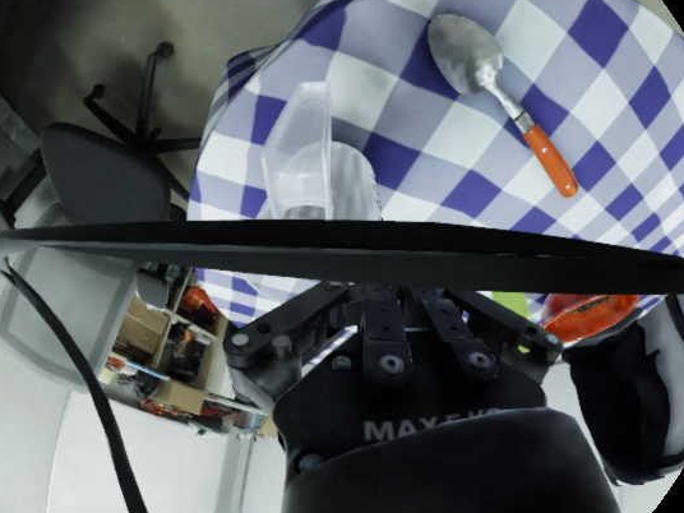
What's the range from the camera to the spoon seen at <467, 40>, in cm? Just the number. 12.0
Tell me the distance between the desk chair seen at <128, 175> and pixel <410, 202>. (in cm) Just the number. 69.6
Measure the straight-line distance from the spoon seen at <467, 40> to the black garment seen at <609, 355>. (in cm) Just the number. 77.2
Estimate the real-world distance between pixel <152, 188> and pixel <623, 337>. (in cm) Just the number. 121.5
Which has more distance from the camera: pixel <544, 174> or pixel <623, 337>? pixel <623, 337>
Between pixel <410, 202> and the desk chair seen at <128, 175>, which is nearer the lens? pixel <410, 202>
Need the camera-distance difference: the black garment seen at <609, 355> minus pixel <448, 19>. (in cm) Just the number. 36.9
